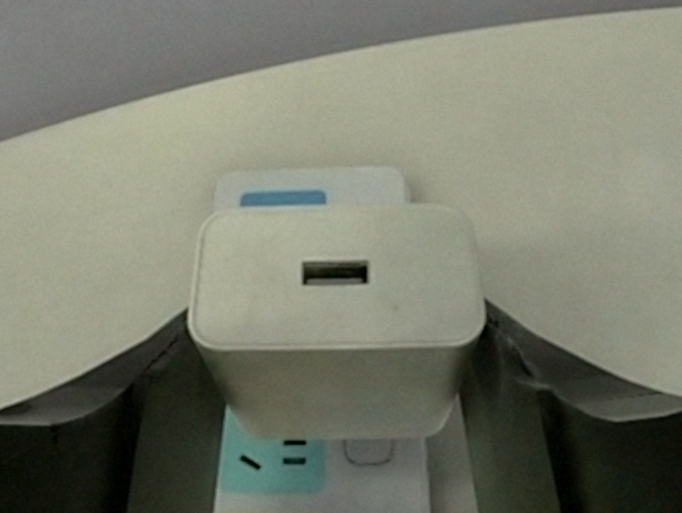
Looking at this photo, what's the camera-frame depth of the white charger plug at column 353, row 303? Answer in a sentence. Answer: I'd estimate 11.9 cm.
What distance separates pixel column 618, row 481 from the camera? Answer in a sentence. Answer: It's about 6.1 cm away.
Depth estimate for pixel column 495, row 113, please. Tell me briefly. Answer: Roughly 32.2 cm.
